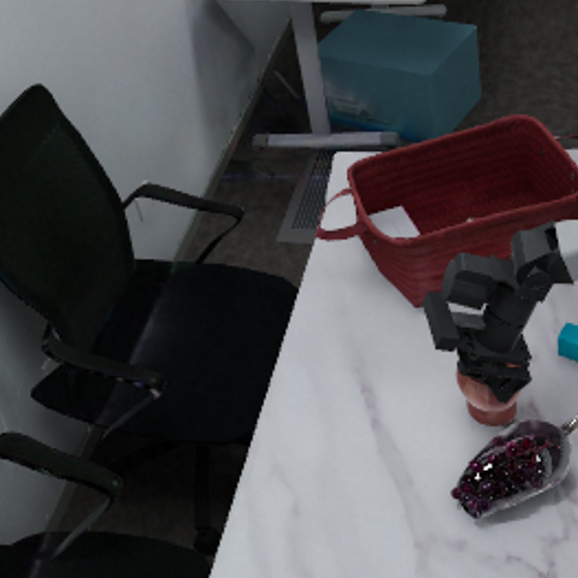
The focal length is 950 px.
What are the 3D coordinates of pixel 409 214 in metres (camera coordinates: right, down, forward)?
(0.231, -0.151, 1.908)

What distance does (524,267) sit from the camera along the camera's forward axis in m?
1.282

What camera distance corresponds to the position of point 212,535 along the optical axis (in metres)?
2.287

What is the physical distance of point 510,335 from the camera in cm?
137.4

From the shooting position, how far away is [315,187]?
10.577ft

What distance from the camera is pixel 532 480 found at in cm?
143.4

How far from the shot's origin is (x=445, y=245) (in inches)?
65.55

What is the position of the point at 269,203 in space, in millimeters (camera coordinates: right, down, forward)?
(-70, -292, 3209)

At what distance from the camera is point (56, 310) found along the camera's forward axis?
1.968 m

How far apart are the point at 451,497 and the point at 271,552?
274mm

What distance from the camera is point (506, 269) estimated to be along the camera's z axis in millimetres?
1336

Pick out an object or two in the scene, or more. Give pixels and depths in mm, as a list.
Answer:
- dark purple grapes (528, 464): 1460 mm
